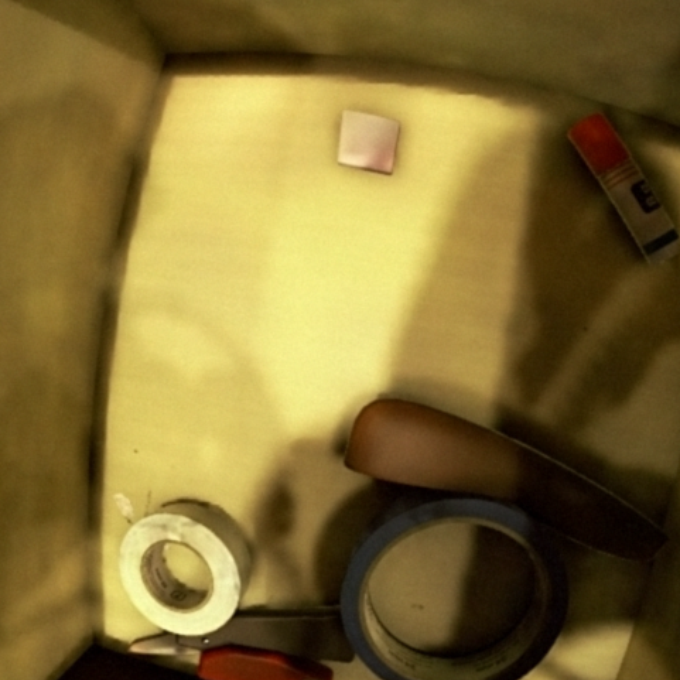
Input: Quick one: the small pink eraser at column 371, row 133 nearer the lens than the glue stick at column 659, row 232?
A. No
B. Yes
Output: A. No
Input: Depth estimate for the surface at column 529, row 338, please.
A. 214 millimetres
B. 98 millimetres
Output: A. 214 millimetres
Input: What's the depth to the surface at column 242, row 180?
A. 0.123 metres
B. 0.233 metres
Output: B. 0.233 metres
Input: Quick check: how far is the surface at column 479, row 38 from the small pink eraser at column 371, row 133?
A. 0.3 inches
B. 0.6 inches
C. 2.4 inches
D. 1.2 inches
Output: C. 2.4 inches
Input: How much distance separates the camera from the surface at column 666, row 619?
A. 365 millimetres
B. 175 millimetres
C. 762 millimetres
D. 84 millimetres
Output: B. 175 millimetres
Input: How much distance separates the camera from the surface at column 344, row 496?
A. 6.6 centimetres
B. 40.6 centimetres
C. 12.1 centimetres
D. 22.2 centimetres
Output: D. 22.2 centimetres
